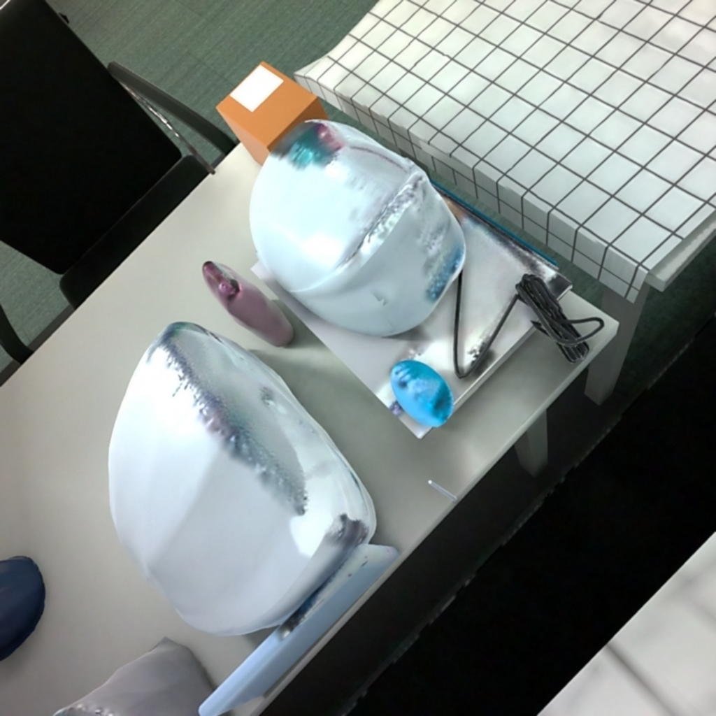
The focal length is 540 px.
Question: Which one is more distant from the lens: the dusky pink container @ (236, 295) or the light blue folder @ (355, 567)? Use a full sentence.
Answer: Of the dusky pink container @ (236, 295) and the light blue folder @ (355, 567), the one with the larger depth is the dusky pink container.

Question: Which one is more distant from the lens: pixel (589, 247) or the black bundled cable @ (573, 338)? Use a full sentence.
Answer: Of pixel (589, 247) and the black bundled cable @ (573, 338), the one with the larger depth is pixel (589, 247).

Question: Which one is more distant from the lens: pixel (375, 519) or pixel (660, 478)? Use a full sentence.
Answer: Of pixel (375, 519) and pixel (660, 478), the one with the larger depth is pixel (660, 478).

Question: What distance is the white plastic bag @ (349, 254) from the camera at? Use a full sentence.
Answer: In camera coordinates, the white plastic bag @ (349, 254) has a depth of 484 millimeters.

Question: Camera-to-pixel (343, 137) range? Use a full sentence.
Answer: Pixel (343, 137) appears at a camera distance of 544 millimeters.

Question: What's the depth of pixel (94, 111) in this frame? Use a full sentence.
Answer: The z-distance from the camera to pixel (94, 111) is 1144 millimeters.

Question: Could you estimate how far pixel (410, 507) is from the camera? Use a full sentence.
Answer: In camera coordinates, pixel (410, 507) has a depth of 557 millimeters.

